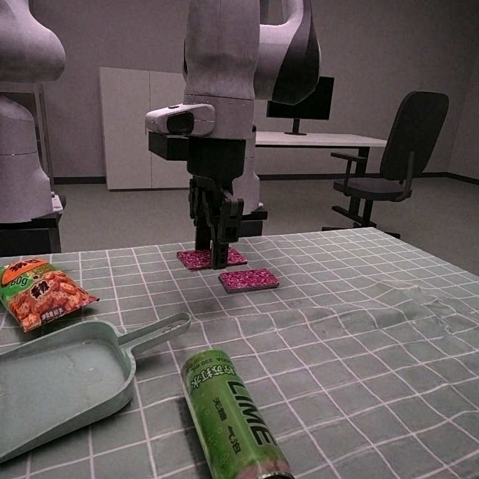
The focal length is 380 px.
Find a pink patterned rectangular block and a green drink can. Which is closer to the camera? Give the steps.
Pink patterned rectangular block: pixel (189, 259), depth ≈ 52.3 cm
Green drink can: pixel (226, 419), depth ≈ 29.8 cm
Compare the depths: 29.8 < 52.3
Answer: green drink can
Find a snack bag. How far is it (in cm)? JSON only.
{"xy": [47, 289], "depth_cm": 50.3}
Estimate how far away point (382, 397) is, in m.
0.40
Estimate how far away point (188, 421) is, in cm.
36.1
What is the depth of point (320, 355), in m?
0.46
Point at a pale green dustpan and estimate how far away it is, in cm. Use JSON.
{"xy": [40, 394], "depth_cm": 37.6}
